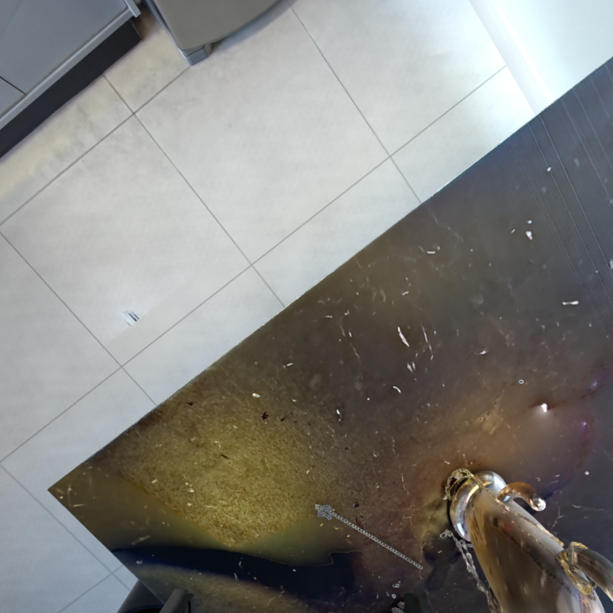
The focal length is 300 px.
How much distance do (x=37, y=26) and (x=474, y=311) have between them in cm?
125.6

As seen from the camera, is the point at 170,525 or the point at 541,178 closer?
the point at 541,178

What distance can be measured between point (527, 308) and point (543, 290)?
0.019 meters

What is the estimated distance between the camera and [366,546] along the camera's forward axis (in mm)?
234

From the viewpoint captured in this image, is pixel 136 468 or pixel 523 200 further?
pixel 136 468

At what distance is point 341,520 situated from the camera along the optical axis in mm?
232

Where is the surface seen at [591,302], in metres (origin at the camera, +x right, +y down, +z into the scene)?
(0.227, -0.003, 0.216)

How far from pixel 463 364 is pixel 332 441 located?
0.123m

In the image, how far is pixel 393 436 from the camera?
9.02 inches

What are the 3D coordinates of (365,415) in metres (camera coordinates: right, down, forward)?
(0.050, 0.090, 0.230)

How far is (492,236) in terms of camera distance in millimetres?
219

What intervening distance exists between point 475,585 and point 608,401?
19.9 cm

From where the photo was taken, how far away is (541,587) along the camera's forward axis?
0.136 metres

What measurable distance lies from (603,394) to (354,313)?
218 millimetres

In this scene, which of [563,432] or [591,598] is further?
[563,432]

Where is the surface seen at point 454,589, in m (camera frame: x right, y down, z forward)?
(0.133, 0.255, 0.230)

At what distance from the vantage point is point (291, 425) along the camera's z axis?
0.234 meters

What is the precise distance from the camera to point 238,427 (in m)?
0.236

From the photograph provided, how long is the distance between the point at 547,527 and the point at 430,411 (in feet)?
0.506

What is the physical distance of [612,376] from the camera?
0.216 meters

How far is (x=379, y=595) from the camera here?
0.770 ft
